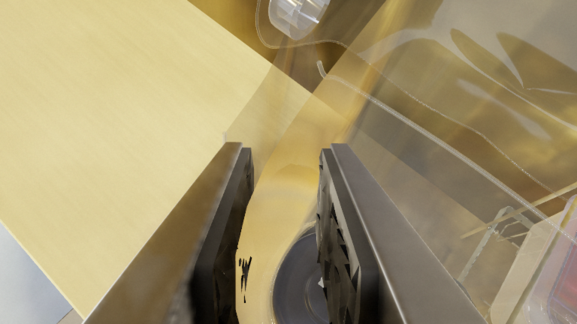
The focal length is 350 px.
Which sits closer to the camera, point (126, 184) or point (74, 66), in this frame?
Point (126, 184).

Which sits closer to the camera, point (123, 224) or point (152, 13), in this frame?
Point (123, 224).

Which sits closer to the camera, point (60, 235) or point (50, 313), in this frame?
Point (60, 235).

